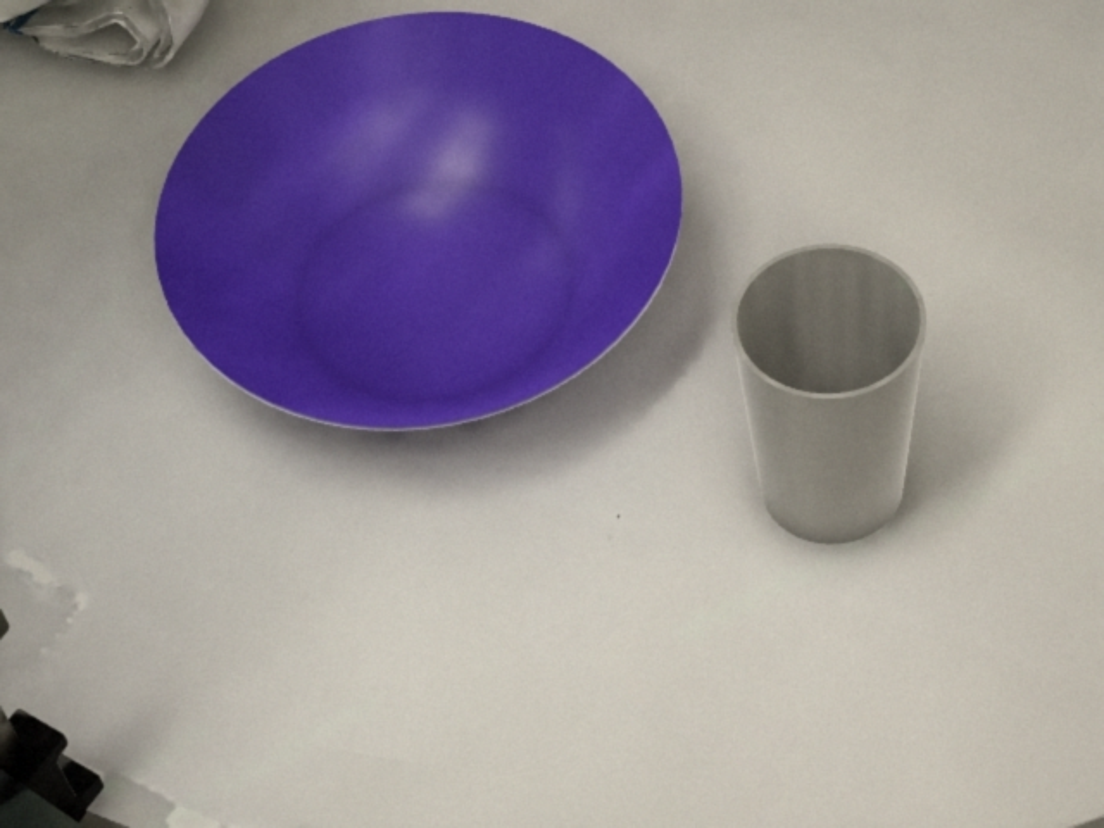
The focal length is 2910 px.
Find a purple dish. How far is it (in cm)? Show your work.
Location: (533, 238)
Edge pixels: (156, 273), (679, 169)
Apparent span = √((679 - 156)² + (273 - 169)²) = 533 px
True span ≈ 20.1 cm
Depth = focal length · true span / apparent span = 2910 · 20.1 / 533 = 109.7 cm
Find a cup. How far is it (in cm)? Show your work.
Location: (832, 370)
Edge pixels: (743, 394), (915, 394)
Apparent span = 915 - 743 = 172 px
True span ≈ 5.9 cm
Depth = focal length · true span / apparent span = 2910 · 5.9 / 172 = 99.8 cm
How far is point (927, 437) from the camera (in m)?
1.076
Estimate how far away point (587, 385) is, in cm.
110.4
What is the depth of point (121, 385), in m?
1.125
